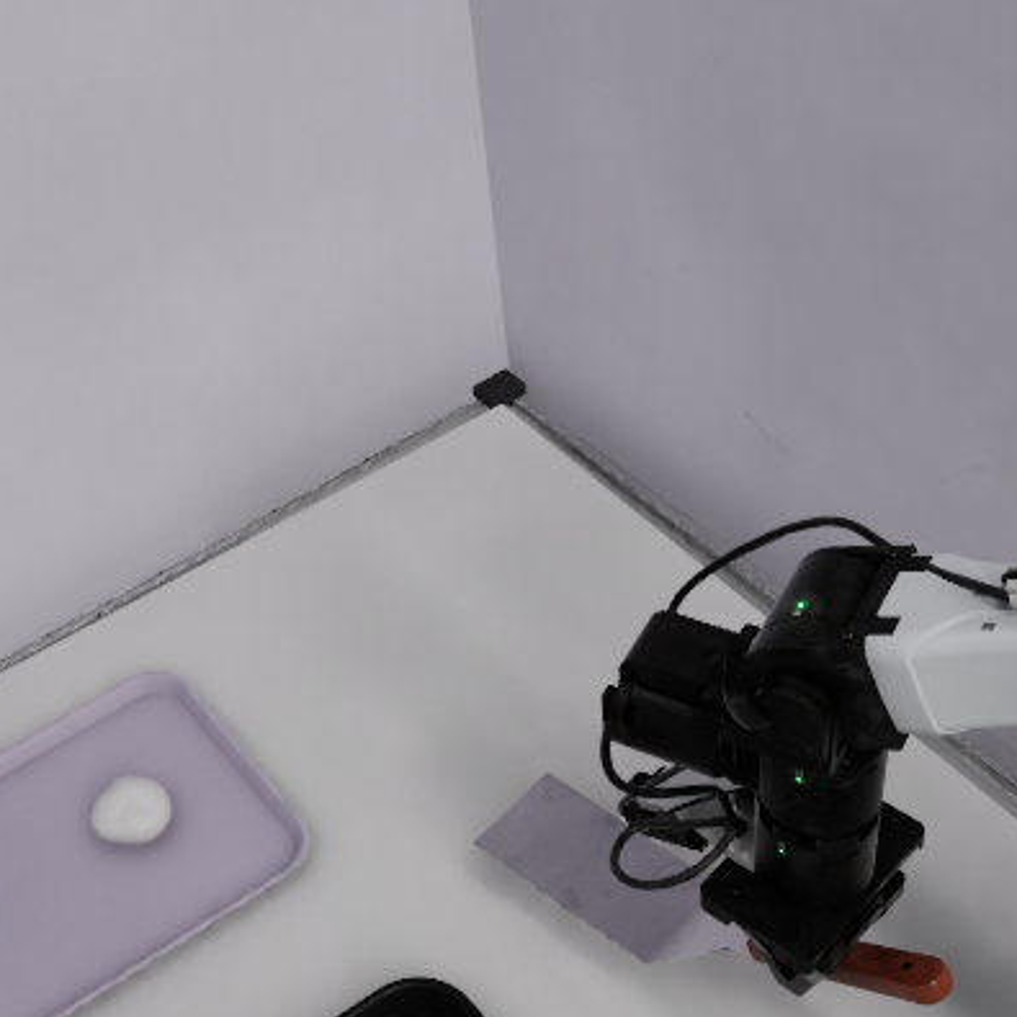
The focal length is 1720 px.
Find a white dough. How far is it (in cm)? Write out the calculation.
Pixel: (132, 802)
Edge pixels: (93, 811), (169, 811)
Size in the image = 169 - 93 = 76 px
True size ≈ 5.2 cm
Depth = focal length * true size / size in the image = 1720 * 5.2 / 76 = 117.7 cm
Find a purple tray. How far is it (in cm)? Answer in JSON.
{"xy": [63, 951], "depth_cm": 110.6}
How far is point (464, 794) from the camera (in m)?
1.15
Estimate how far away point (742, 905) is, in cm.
83.2
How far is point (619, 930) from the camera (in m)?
0.99
